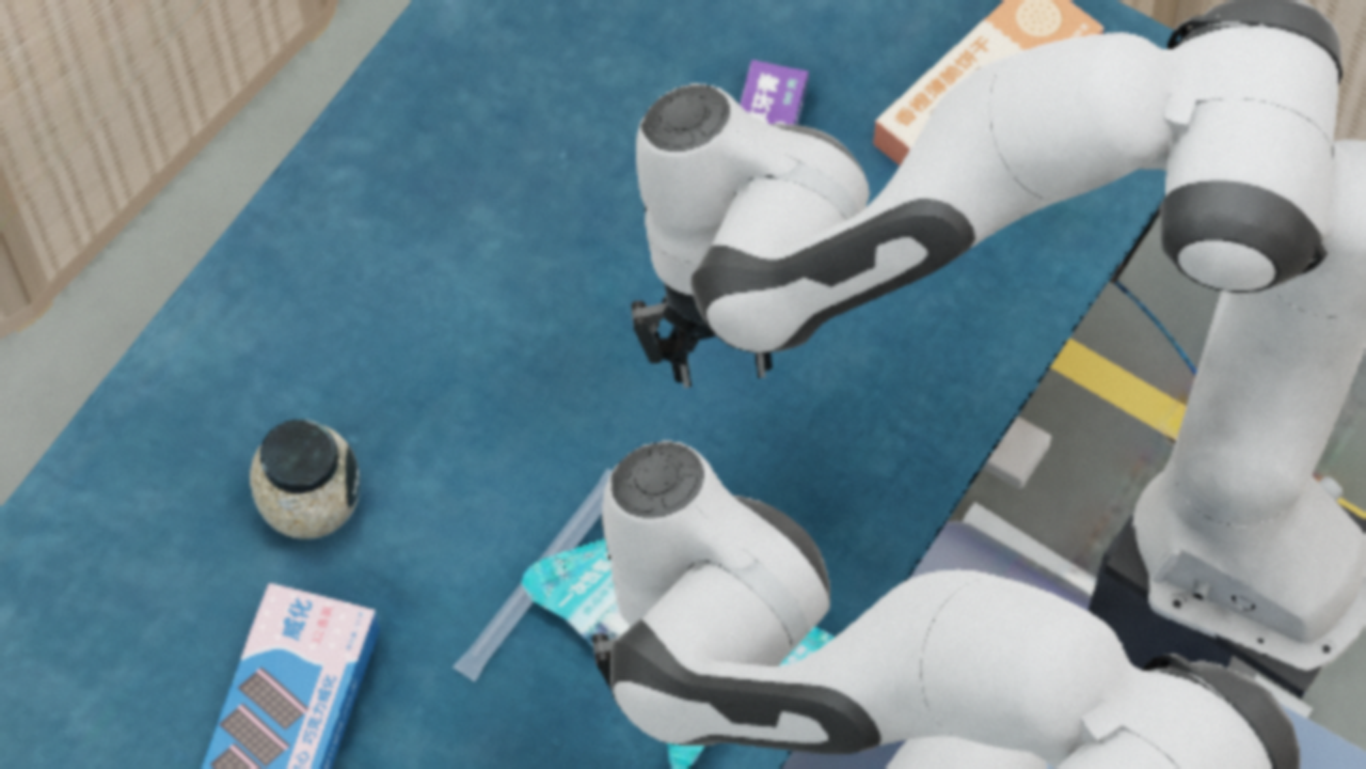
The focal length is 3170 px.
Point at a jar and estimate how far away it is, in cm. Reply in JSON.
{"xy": [336, 498], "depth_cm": 276.6}
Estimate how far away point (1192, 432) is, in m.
2.450
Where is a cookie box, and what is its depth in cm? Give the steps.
Pixel: (314, 652)
Opposite edges: (237, 671), (349, 711)
Apparent size = sqrt((349 - 237)**2 + (711 - 671)**2) = 119 px
Physical size ~ 10.2 cm
Distance from the camera = focal length * physical size / apparent size = 3170 * 10.2 / 119 = 271.7 cm
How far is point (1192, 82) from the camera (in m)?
2.199
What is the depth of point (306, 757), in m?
2.677
